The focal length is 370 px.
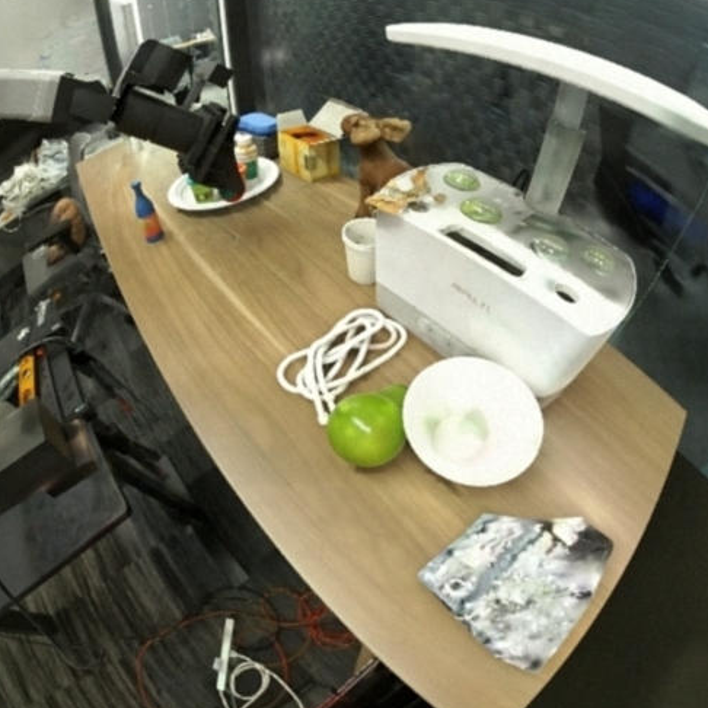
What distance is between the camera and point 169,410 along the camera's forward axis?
152.1 centimetres

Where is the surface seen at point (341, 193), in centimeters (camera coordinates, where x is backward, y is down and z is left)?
(-60.5, -28.3, 2.2)

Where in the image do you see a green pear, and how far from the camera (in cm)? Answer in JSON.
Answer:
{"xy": [378, 427], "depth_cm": 27.7}

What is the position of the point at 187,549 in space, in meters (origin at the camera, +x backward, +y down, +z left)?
(-1.166, 0.749, 0.632)

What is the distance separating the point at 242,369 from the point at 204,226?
1.007 ft

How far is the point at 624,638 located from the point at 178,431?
1619 mm

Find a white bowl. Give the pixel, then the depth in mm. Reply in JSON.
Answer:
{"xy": [477, 442], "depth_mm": 329}

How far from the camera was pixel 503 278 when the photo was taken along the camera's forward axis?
0.26 m

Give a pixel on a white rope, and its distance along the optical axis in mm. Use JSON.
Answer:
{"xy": [369, 318], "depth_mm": 422}

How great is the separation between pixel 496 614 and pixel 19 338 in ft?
3.26

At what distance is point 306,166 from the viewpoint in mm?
600

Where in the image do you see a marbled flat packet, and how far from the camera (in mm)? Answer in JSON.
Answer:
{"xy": [516, 592], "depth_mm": 242}

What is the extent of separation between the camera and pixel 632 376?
1.239 ft

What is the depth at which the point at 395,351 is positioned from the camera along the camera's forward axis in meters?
0.39

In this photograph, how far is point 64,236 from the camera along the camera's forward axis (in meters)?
1.25

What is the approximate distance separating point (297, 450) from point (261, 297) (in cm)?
20.8

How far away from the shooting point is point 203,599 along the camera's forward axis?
105.7 cm

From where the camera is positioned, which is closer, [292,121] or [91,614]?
[292,121]

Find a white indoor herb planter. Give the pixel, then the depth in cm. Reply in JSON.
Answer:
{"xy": [463, 289], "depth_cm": 30.3}

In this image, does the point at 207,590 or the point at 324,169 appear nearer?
the point at 324,169

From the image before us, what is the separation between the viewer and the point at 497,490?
12.07 inches

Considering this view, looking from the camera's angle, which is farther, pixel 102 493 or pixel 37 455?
pixel 102 493
